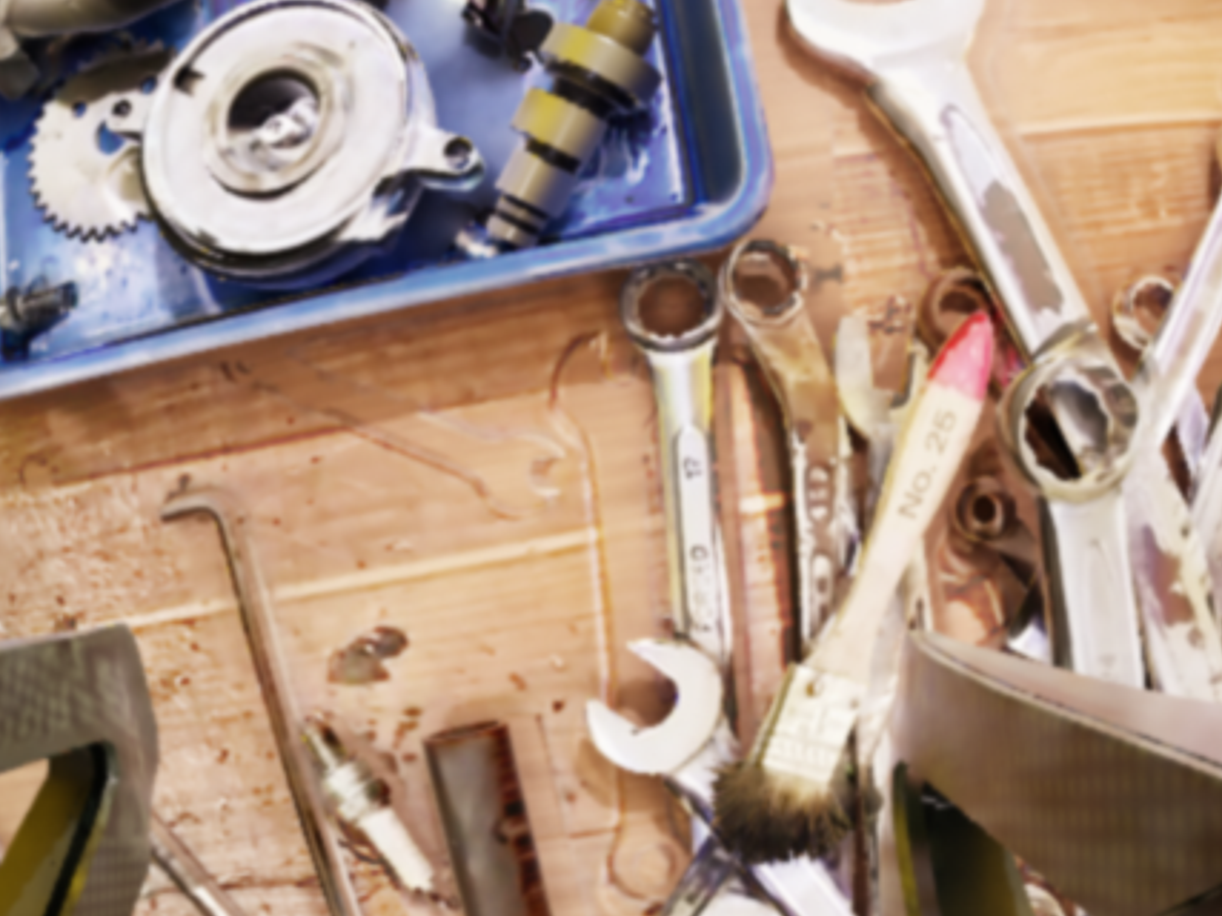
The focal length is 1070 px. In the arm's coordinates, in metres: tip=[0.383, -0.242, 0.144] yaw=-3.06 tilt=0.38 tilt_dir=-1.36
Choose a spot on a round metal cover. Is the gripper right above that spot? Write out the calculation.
Round metal cover: pixel (284, 95)
Spot straight below the gripper: (652, 580)
Offset right in the image ≈ -0.109 m
Offset up in the image ≈ 0.142 m
Image right, in the arm's axes = (cos(yaw), sin(yaw)) = (cos(-3.06), sin(-3.06)) = (-0.997, -0.082)
Image up, in the arm's axes = (-sin(yaw), cos(yaw)) = (0.082, -0.997)
Move = offset right × image right + offset up × image up = -0.109 × (-0.997, -0.082) + 0.142 × (0.082, -0.997) = (0.120, -0.133) m
Goal = tip + move = (0.383, -0.242) + (0.120, -0.133) = (0.503, -0.375) m
Length of the move = √(0.120² + (-0.133)²) = 0.179 m
Lined up (within 0.02 m)? 0.179 ≥ 0.02, so no
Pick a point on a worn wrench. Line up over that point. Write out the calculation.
Worn wrench: pixel (828, 456)
Spot straight below the gripper: (652, 580)
Offset right in the image ≈ 0.049 m
Offset up in the image ≈ 0.034 m
Image right, in the arm's axes = (cos(yaw), sin(yaw)) = (cos(-3.06), sin(-3.06)) = (-0.997, -0.082)
Image up, in the arm's axes = (-sin(yaw), cos(yaw)) = (0.082, -0.997)
Move = offset right × image right + offset up × image up = 0.049 × (-0.997, -0.082) + 0.034 × (0.082, -0.997) = (-0.046, -0.038) m
Goal = tip + move = (0.383, -0.242) + (-0.046, -0.038) = (0.337, -0.280) m
Length of the move = √((-0.046)² + (-0.038)²) = 0.060 m
Lined up to begin with (within 0.02 m)? 0.060 ≥ 0.02, so no
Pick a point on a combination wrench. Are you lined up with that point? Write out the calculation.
Combination wrench: pixel (1214, 293)
Spot straight below the gripper: (652, 580)
Offset right in the image ≈ 0.166 m
Offset up in the image ≈ 0.085 m
Image right, in the arm's axes = (cos(yaw), sin(yaw)) = (cos(-3.06), sin(-3.06)) = (-0.997, -0.082)
Image up, in the arm's axes = (-sin(yaw), cos(yaw)) = (0.082, -0.997)
Move = offset right × image right + offset up × image up = 0.166 × (-0.997, -0.082) + 0.085 × (0.082, -0.997) = (-0.159, -0.098) m
Goal = tip + move = (0.383, -0.242) + (-0.159, -0.098) = (0.224, -0.340) m
Length of the move = √((-0.159)² + (-0.098)²) = 0.187 m
Lined up (within 0.02 m)? 0.187 ≥ 0.02, so no
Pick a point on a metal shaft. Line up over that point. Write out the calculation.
Metal shaft: pixel (568, 124)
Spot straight below the gripper: (652, 580)
Offset right in the image ≈ -0.022 m
Offset up in the image ≈ 0.125 m
Image right, in the arm's axes = (cos(yaw), sin(yaw)) = (cos(-3.06), sin(-3.06)) = (-0.997, -0.082)
Image up, in the arm's axes = (-sin(yaw), cos(yaw)) = (0.082, -0.997)
Move = offset right × image right + offset up × image up = -0.022 × (-0.997, -0.082) + 0.125 × (0.082, -0.997) = (0.032, -0.123) m
Goal = tip + move = (0.383, -0.242) + (0.032, -0.123) = (0.415, -0.365) m
Length of the move = √(0.032² + (-0.123)²) = 0.127 m
Lined up to begin with (within 0.02 m)? 0.127 ≥ 0.02, so no
